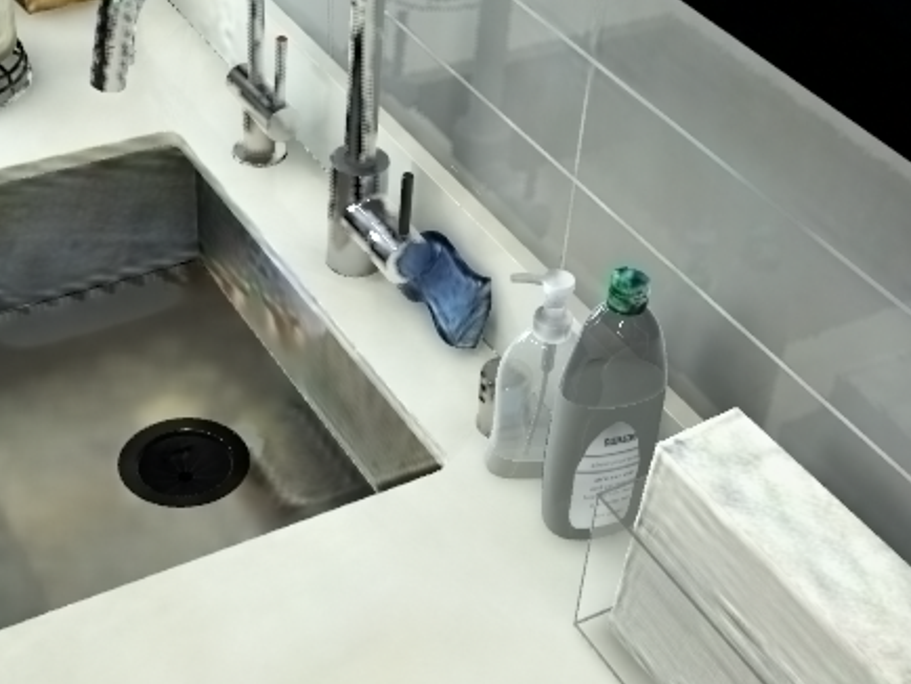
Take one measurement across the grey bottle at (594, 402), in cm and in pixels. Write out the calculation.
Actual span ≈ 7.9 cm
Edge pixels: (556, 395), (660, 415)
Span in the image = sqrt((660 - 556)^2 + (415 - 395)^2) = 106 px
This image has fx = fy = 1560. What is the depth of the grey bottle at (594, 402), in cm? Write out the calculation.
Depth = focal length * actual span / span in the image = 1560 * 7.9 / 106 = 116.3 cm
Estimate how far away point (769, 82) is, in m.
0.969
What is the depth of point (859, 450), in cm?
99.5
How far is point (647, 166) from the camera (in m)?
1.108
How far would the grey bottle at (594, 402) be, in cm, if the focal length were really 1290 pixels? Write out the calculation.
Depth = focal length * actual span / span in the image = 1290 * 7.9 / 106 = 96.1 cm
